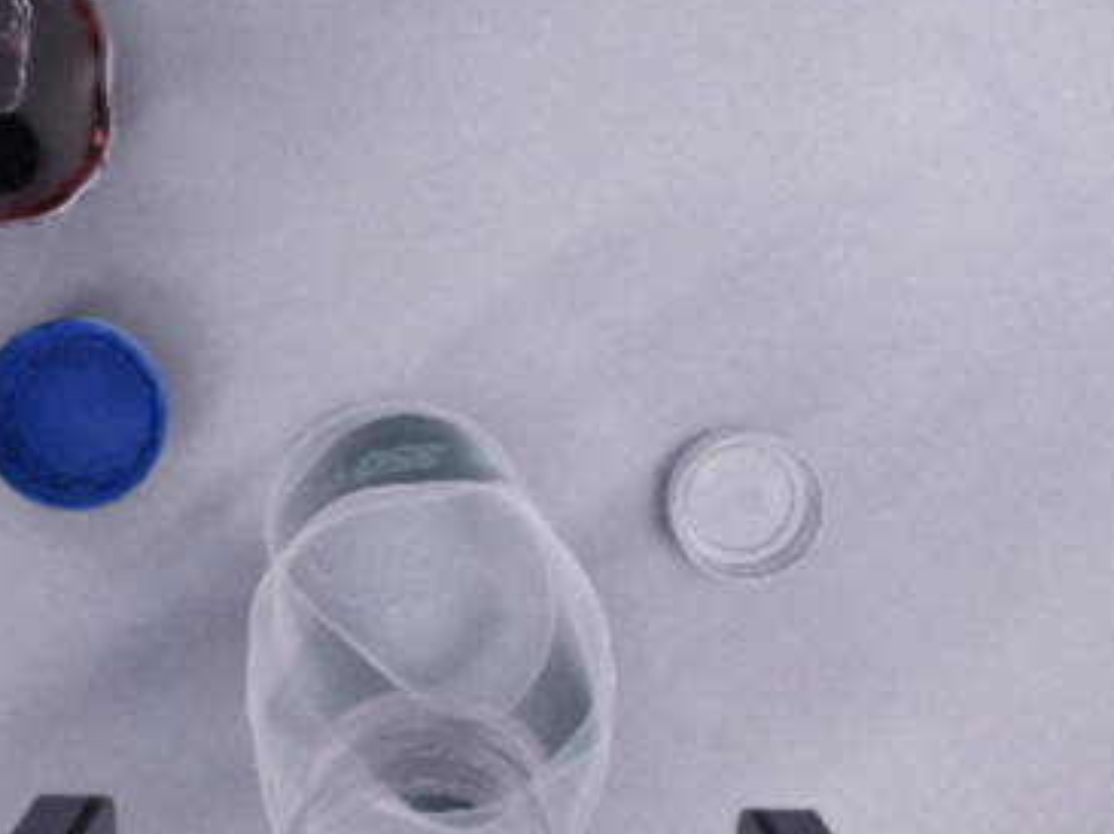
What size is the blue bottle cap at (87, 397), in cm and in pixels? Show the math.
Actual span ≈ 4.0 cm
Edge pixels: (4, 480), (141, 344)
Apparent span = √((141 - 4)² + (480 - 344)²) = 193 px
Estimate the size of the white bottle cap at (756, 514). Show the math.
Actual span ≈ 3.4 cm
Edge pixels: (689, 447), (803, 561)
Apparent span = √((803 - 689)² + (561 - 447)²) = 161 px
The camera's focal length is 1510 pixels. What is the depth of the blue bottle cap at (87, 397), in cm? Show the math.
Depth = focal length · actual span / apparent span = 1510 · 4.0 / 193 = 31.3 cm
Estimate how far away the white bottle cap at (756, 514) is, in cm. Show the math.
Depth = focal length · actual span / apparent span = 1510 · 3.4 / 161 = 31.9 cm
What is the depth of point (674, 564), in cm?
33.0
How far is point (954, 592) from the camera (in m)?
0.331
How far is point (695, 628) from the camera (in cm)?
33.3
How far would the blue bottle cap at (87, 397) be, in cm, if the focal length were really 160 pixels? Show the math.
Depth = focal length · actual span / apparent span = 160 · 4.0 / 193 = 3.3 cm
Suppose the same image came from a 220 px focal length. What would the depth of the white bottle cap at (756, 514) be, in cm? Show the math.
Depth = focal length · actual span / apparent span = 220 · 3.4 / 161 = 4.6 cm
